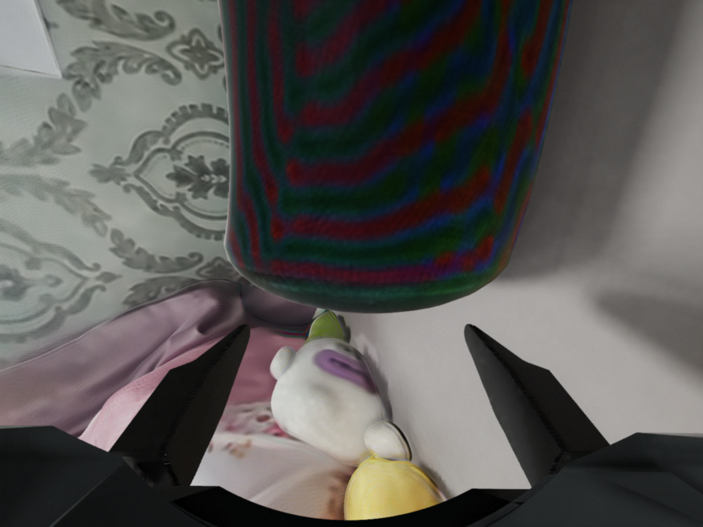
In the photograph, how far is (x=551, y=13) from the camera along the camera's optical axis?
99mm

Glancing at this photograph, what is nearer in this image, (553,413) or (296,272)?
(553,413)

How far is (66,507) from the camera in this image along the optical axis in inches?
0.49

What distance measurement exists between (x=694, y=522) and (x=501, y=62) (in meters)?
0.116

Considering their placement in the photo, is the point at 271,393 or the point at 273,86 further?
the point at 271,393

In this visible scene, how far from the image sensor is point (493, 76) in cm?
9.3

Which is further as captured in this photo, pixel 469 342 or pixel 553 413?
pixel 469 342

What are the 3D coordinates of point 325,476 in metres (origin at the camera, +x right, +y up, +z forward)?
(-0.027, -0.221, 0.299)

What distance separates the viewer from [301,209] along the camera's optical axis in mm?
106

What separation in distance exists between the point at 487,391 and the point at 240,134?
0.456 feet

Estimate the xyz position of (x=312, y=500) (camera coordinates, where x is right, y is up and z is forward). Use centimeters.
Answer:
(-3.7, -22.3, 27.0)

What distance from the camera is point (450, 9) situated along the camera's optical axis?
0.085m

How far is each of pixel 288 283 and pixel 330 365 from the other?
0.248m

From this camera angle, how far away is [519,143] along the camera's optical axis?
10.8 cm

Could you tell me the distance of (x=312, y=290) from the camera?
0.116m

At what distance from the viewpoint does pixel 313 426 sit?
0.296 metres

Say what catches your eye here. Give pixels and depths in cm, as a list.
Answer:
- white plush toy (339, 414): 30.5 cm

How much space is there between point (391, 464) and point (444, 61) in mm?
298
